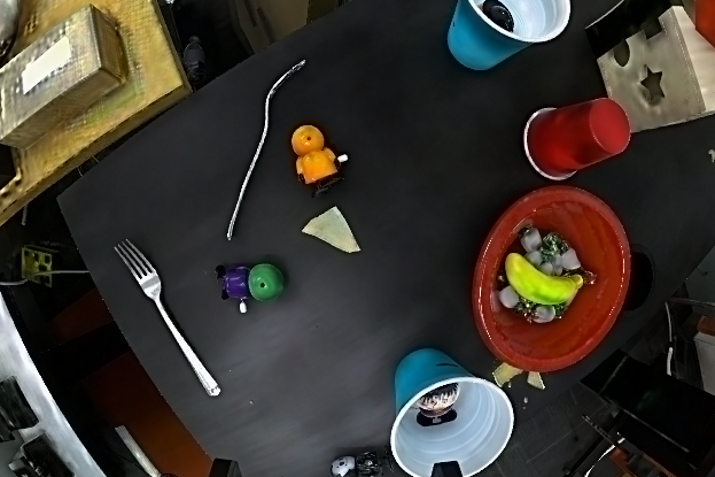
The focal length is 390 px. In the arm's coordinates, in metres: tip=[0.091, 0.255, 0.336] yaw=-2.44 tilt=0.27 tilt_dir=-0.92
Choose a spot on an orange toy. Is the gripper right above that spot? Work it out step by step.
Orange toy: pixel (311, 159)
Where the gripper would land: (340, 296)
Offset right in the picture ≈ -0.025 m
Offset up in the picture ≈ 0.127 m
Picture right, in the arm's axes = (cos(yaw), sin(yaw)) = (cos(-2.44), sin(-2.44)) = (-0.764, -0.645)
Picture up, in the arm's axes = (-sin(yaw), cos(yaw)) = (0.645, -0.764)
Move = offset right × picture right + offset up × picture up = -0.025 × (-0.764, -0.645) + 0.127 × (0.645, -0.764) = (0.101, -0.081) m
Goal = tip + move = (0.091, 0.255) + (0.101, -0.081) = (0.192, 0.174) m
Distance to move = √(0.101² + (-0.081)²) = 0.129 m
Lined up (within 0.02 m)? 0.129 ≥ 0.02, so no
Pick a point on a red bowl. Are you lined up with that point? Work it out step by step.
Red bowl: pixel (604, 245)
Where the gripper would land: (340, 296)
Offset right in the picture ≈ 0.267 m
Offset up in the picture ≈ 0.044 m
Picture right, in the arm's axes = (cos(yaw), sin(yaw)) = (cos(-2.44), sin(-2.44)) = (-0.764, -0.645)
Picture up, in the arm's axes = (-sin(yaw), cos(yaw)) = (0.645, -0.764)
Move = offset right × picture right + offset up × picture up = 0.267 × (-0.764, -0.645) + 0.044 × (0.645, -0.764) = (-0.176, -0.206) m
Goal = tip + move = (0.091, 0.255) + (-0.176, -0.206) = (-0.085, 0.049) m
Distance to move = √((-0.176)² + (-0.206)²) = 0.271 m
Lined up (within 0.02 m)? 0.271 ≥ 0.02, so no
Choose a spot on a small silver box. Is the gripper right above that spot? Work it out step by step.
Small silver box: pixel (18, 92)
Where the gripper would land: (340, 296)
Offset right in the picture ≈ -0.335 m
Offset up in the picture ≈ 0.202 m
Picture right, in the arm's axes = (cos(yaw), sin(yaw)) = (cos(-2.44), sin(-2.44)) = (-0.764, -0.645)
Picture up, in the arm's axes = (-sin(yaw), cos(yaw)) = (0.645, -0.764)
Move = offset right × picture right + offset up × picture up = -0.335 × (-0.764, -0.645) + 0.202 × (0.645, -0.764) = (0.386, 0.062) m
Goal = tip + move = (0.091, 0.255) + (0.386, 0.062) = (0.477, 0.317) m
Distance to move = √(0.386² + 0.062²) = 0.391 m
Lined up (within 0.02 m)? 0.391 ≥ 0.02, so no
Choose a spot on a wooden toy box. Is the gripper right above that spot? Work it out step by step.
Wooden toy box: pixel (658, 93)
Where the gripper would land: (340, 296)
Offset right in the picture ≈ 0.332 m
Offset up in the picture ≈ 0.199 m
Picture right, in the arm's axes = (cos(yaw), sin(yaw)) = (cos(-2.44), sin(-2.44)) = (-0.764, -0.645)
Picture up, in the arm's axes = (-sin(yaw), cos(yaw)) = (0.645, -0.764)
Move = offset right × picture right + offset up × picture up = 0.332 × (-0.764, -0.645) + 0.199 × (0.645, -0.764) = (-0.125, -0.366) m
Goal = tip + move = (0.091, 0.255) + (-0.125, -0.366) = (-0.034, -0.111) m
Distance to move = √((-0.125)² + (-0.366)²) = 0.387 m
Lined up (within 0.02 m)? 0.387 ≥ 0.02, so no
